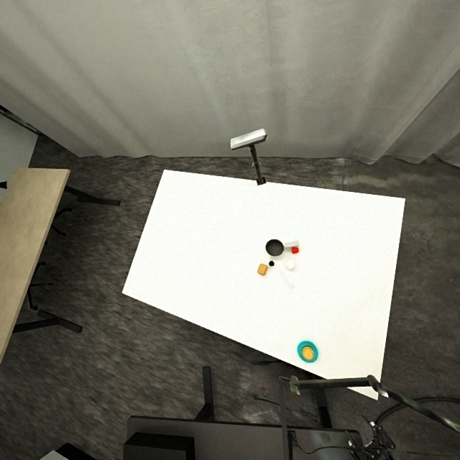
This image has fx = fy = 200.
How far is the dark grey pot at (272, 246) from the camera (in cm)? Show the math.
Actual span: about 10.1 cm
Edge pixels: (268, 253), (281, 241)
Apparent span = sqrt((281 - 268)^2 + (253 - 241)^2) = 18 px
Depth = focal length * actual span / apparent span = 200 * 10.1 / 18 = 112.2 cm
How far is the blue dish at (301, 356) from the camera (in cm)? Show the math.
Actual span: about 9.5 cm
Edge pixels: (300, 358), (314, 344)
Apparent span = sqrt((314 - 300)^2 + (358 - 344)^2) = 20 px
Depth = focal length * actual span / apparent span = 200 * 9.5 / 20 = 95.0 cm
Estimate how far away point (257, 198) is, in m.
1.223
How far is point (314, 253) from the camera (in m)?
1.056
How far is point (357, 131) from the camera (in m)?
1.552
